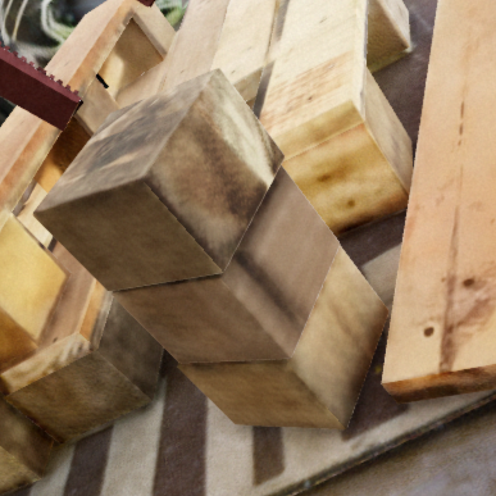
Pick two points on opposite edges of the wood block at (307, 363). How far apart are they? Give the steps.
Real span ≈ 11.6 cm
Endpoints: (230, 419), (385, 307)
Span in pixels = sqrt((385 - 230)^2 + (419 - 307)^2) = 191 px
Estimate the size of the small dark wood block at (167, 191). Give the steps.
Real span ≈ 12.0 cm
Endpoints: (87, 270), (251, 110)
Span in pixels = sqrt((251 - 87)^2 + (270 - 110)^2) = 229 px
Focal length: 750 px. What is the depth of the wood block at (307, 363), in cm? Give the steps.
Depth = focal length * real span / span in pixels = 750 * 11.6 / 191 = 45.5 cm
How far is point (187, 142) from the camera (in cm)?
35.1
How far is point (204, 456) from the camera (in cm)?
47.0
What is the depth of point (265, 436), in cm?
45.0
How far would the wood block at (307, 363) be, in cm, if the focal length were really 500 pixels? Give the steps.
Depth = focal length * real span / span in pixels = 500 * 11.6 / 191 = 30.4 cm
